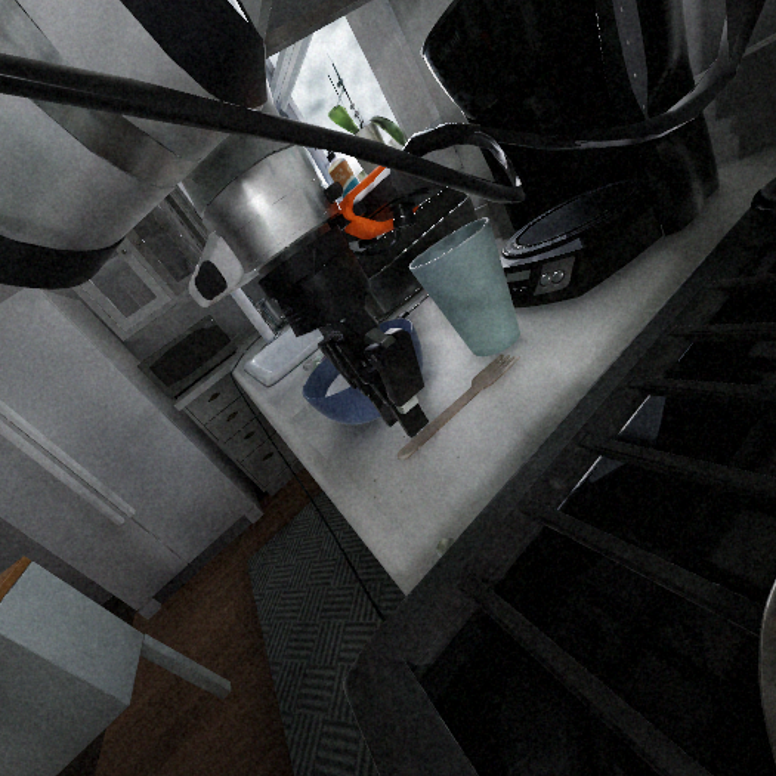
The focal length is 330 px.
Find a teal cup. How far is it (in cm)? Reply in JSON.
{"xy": [466, 256], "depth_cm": 31.2}
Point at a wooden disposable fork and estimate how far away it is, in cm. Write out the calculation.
Location: (501, 365)
Opposite edges: (397, 455), (509, 357)
Apparent size = √((509 - 397)² + (455 - 357)²) = 149 px
Actual size ≈ 15.7 cm
Depth = focal length · actual size / apparent size = 330 · 15.7 / 149 = 34.8 cm
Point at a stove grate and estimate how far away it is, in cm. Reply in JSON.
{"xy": [410, 764], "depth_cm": 12.5}
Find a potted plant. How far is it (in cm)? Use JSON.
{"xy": [395, 132], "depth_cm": 82.1}
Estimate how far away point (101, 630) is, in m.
1.056
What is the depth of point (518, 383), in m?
0.311
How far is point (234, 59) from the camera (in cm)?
13.1
